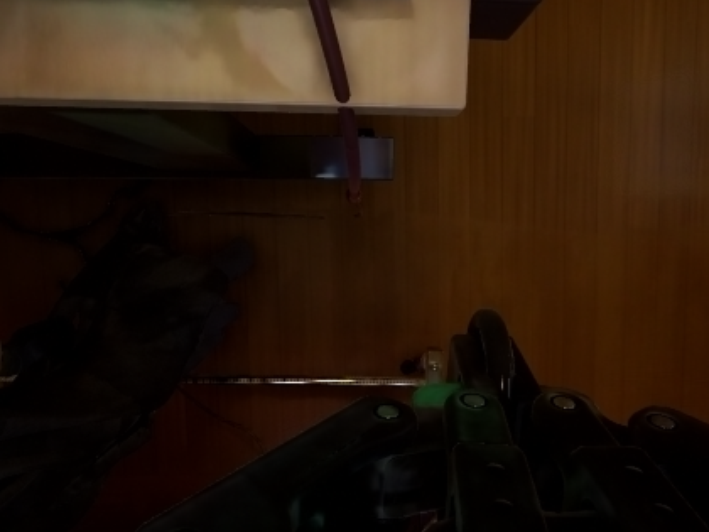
[INFO] the clothes rack at (424, 363) observed depth: 100.1cm.
[INFO] the surface at (353, 487) depth: 12.5cm.
[INFO] farther from lens, the surface at (380, 76) or the surface at (373, 222): The surface at (373, 222).
[INFO] the surface at (633, 466) z-depth: 9.3cm.
[INFO] d(the surface at (34, 308), the black clothes hanger at (483, 326)): 109.7cm.
[INFO] farther target (the black clothes hanger at (483, 326), the surface at (552, 17)): The surface at (552, 17).
[INFO] distance camera to the surface at (645, 325): 107.9cm.
